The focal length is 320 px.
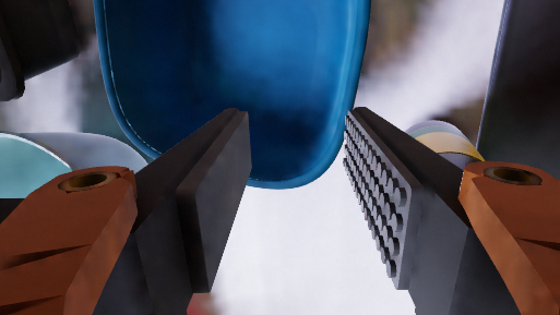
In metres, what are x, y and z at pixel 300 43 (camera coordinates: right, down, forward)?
(0.018, -0.092, 0.272)

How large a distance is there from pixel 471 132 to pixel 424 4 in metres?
0.104

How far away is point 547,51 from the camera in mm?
217

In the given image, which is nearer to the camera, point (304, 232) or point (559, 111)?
point (559, 111)

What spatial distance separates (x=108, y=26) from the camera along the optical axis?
23.2cm

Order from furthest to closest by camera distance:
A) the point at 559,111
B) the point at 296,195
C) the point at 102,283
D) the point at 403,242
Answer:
the point at 296,195, the point at 559,111, the point at 403,242, the point at 102,283

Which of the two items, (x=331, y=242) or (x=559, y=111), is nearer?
(x=559, y=111)

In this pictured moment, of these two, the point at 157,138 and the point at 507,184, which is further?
the point at 157,138

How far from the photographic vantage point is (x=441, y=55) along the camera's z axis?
24.4 cm

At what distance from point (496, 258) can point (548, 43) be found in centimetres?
26.3

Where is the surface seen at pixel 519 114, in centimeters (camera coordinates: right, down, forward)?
(17.8, -3.1, 23.4)

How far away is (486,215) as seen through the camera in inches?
1.20

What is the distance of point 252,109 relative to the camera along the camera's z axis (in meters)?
0.302

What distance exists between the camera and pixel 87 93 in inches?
14.06

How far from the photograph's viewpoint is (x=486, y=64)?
237 mm

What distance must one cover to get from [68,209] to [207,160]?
1.21 inches

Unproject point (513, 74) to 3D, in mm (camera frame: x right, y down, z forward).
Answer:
(168, -59, 227)

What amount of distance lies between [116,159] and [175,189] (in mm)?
297

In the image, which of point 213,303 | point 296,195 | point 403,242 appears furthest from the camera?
point 213,303

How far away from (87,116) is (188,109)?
142mm

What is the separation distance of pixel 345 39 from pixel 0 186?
363 mm

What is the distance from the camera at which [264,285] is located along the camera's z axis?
37.3cm

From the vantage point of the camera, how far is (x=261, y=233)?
350mm
